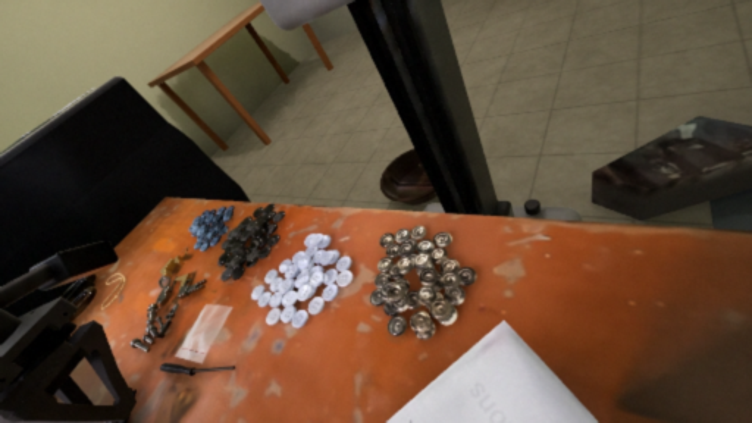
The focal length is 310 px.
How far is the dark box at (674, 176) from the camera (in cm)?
90.1
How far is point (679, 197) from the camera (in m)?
0.855
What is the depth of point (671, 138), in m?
0.896
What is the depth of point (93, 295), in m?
0.428
